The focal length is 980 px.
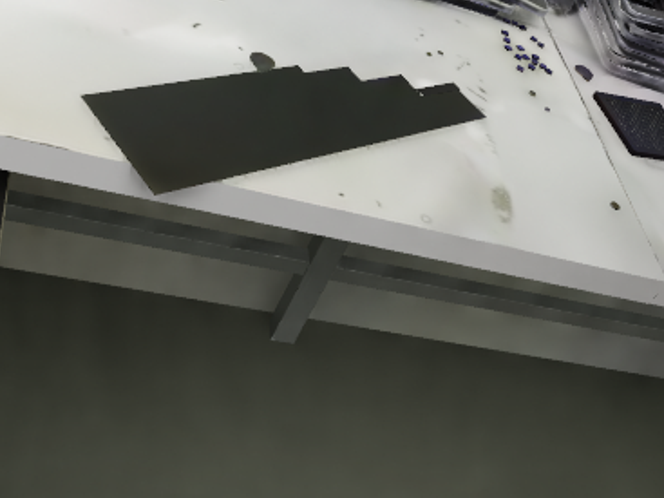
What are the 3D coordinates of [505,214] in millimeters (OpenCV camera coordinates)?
(125, -25, 701)

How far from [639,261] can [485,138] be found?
0.15 m

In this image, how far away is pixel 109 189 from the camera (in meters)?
0.60

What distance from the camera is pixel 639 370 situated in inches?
72.71

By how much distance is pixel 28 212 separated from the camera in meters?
1.33

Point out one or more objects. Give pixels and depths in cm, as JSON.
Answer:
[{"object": "black stepped sheet", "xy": [223, 138], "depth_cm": 63.6}]

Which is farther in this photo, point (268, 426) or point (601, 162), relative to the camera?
point (268, 426)

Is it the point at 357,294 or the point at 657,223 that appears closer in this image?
the point at 657,223

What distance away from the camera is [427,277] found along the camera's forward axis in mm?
1532

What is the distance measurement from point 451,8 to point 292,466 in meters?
0.76

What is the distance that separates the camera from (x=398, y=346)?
1.67 meters

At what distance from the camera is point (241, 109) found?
2.184ft

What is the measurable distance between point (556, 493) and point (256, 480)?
1.660 ft

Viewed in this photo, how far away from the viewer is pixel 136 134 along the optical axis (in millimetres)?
607

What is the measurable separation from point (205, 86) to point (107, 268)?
2.887 feet

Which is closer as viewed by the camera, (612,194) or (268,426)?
(612,194)

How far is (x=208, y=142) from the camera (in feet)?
2.06

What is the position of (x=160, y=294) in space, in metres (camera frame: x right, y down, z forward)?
(-0.266, 0.070, 1.550)
